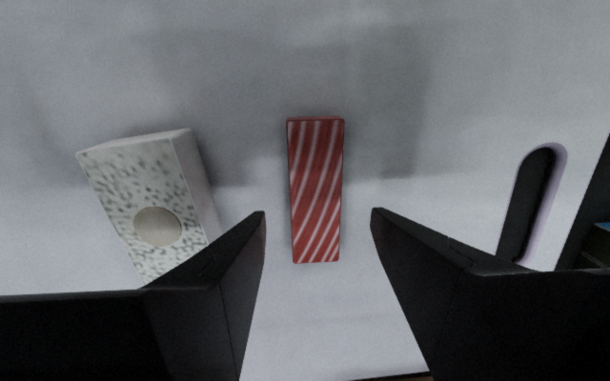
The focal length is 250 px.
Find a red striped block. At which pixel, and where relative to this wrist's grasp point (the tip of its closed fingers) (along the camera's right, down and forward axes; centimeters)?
(319, 181), offset (0.1, -1.7, 0.8)

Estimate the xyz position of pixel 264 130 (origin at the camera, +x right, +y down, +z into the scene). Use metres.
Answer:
(-0.019, -0.028, 0.117)

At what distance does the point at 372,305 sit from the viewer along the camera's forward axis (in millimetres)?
165

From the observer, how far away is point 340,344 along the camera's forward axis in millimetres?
178

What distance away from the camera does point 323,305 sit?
162 mm

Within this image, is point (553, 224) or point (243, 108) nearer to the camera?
point (243, 108)

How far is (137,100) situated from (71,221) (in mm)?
75

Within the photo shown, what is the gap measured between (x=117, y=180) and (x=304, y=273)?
105mm

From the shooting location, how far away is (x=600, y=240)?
6.02 inches

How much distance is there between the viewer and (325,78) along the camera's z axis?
110mm

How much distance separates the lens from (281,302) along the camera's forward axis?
0.522ft

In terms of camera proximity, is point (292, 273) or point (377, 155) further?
point (292, 273)

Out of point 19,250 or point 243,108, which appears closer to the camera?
point 243,108

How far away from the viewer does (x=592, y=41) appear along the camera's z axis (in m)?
0.110

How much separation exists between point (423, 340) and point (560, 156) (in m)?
0.130

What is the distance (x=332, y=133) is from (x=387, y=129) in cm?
3.0

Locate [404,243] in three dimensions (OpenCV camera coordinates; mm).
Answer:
(32, 17, 80)

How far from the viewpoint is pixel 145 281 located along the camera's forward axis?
0.119 meters
